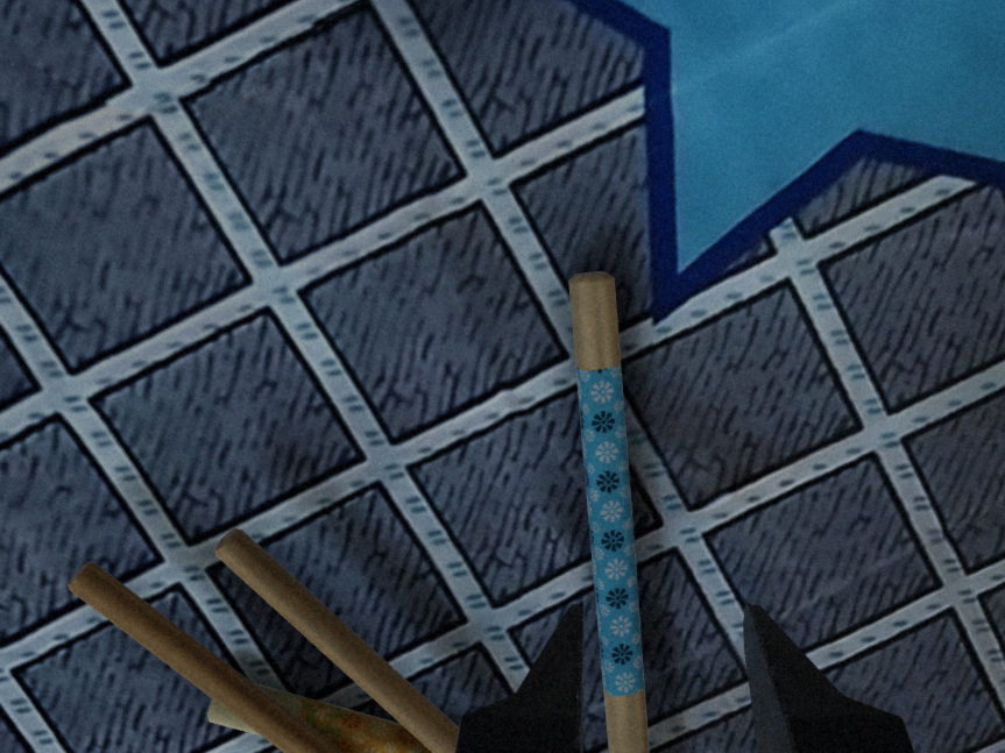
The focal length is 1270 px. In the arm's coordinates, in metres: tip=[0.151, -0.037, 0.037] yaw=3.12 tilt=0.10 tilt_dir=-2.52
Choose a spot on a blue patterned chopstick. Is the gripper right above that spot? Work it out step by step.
Blue patterned chopstick: pixel (599, 395)
Spot straight below the gripper: (614, 430)
Error right in the picture ~ -0.003 m
Error up in the picture ~ 0.007 m
Picture right, in the arm's axes = (cos(yaw), sin(yaw)) = (cos(3.12), sin(3.12)) = (-1.000, 0.022)
Picture up, in the arm's axes = (-sin(yaw), cos(yaw)) = (-0.022, -1.000)
Move = error right * picture right + error up * picture up = -0.003 * (-1.000, 0.022) + 0.007 * (-0.022, -1.000) = (0.003, -0.007) m
Target = tip + move = (0.151, -0.037) + (0.003, -0.007) = (0.154, -0.044) m
Distance to move = sqrt(0.003**2 + (-0.007)**2) = 0.008 m
Lined up (within 0.02 m)? 0.008 < 0.02, so yes
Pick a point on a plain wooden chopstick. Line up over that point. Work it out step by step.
Plain wooden chopstick: pixel (280, 724)
Spot straight below the gripper: (614, 430)
Error right in the picture ~ -0.064 m
Error up in the picture ~ -0.056 m
Picture right, in the arm's axes = (cos(yaw), sin(yaw)) = (cos(3.12), sin(3.12)) = (-1.000, 0.022)
Picture up, in the arm's axes = (-sin(yaw), cos(yaw)) = (-0.022, -1.000)
Move = error right * picture right + error up * picture up = -0.064 * (-1.000, 0.022) + (-0.056) * (-0.022, -1.000) = (0.065, 0.055) m
Target = tip + move = (0.151, -0.037) + (0.065, 0.055) = (0.216, 0.018) m
Distance to move = sqrt(0.065**2 + 0.055**2) = 0.085 m
Lined up to begin with (within 0.02 m)? 0.085 >= 0.02, so no
